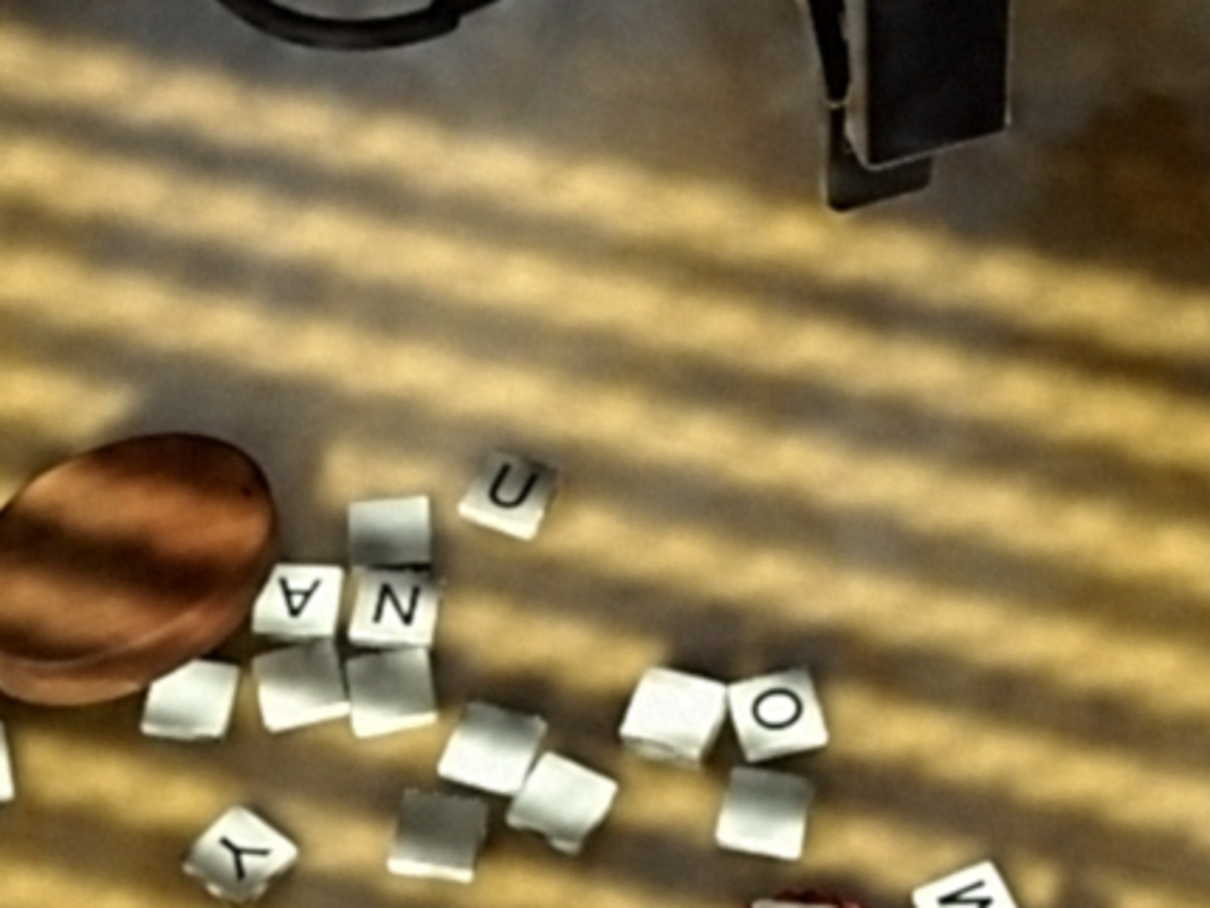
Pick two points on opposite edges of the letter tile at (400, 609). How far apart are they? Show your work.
True span ≈ 1.9 cm
Edge pixels: (355, 605), (439, 614)
Span in pixels = √((439 − 355)² + (614 − 605)²) = 84 px
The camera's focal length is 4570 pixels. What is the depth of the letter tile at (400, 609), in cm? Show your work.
Depth = focal length × true span ÷ span in pixels = 4570 × 1.9 ÷ 84 = 103.4 cm
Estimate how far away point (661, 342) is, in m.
1.074
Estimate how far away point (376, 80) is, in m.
1.127
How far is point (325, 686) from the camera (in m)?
1.010
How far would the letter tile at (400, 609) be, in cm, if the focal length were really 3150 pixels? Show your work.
Depth = focal length × true span ÷ span in pixels = 3150 × 1.9 ÷ 84 = 71.2 cm
